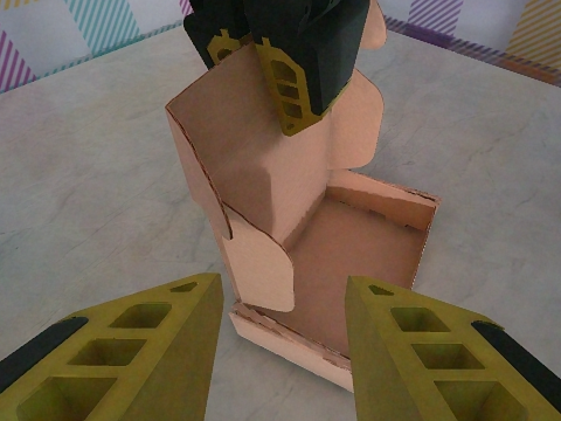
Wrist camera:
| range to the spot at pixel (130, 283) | 11 inches. |
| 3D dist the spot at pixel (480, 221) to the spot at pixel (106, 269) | 13 inches. |
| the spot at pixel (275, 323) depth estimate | 8 inches. |
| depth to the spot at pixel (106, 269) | 11 inches. |
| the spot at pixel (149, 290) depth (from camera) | 3 inches. |
